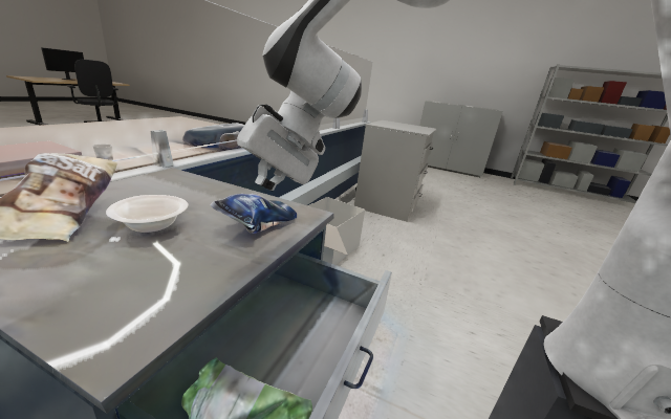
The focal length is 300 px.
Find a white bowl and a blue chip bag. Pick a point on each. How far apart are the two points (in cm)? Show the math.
White bowl: pixel (156, 214), depth ≈ 70.4 cm
Blue chip bag: pixel (266, 216), depth ≈ 69.1 cm
Gap across the image ≈ 26.5 cm
Depth gap = 70.4 - 69.1 = 1.3 cm
Straight-line distance = sqrt(gap across the image^2 + depth gap^2) = sqrt(26.5^2 + 1.3^2) = 26.5 cm
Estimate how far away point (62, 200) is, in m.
0.599
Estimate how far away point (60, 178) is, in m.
0.612
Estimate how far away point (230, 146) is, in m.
1.766
